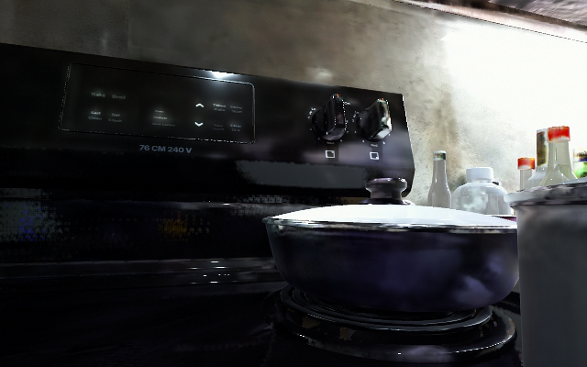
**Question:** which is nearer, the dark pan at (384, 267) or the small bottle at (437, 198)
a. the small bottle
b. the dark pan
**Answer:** b.

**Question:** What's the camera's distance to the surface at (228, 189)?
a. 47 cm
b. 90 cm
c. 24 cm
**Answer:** a.

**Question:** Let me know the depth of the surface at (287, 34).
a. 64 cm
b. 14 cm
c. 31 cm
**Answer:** a.

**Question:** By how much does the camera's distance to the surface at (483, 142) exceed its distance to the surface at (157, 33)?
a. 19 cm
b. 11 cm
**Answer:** a.

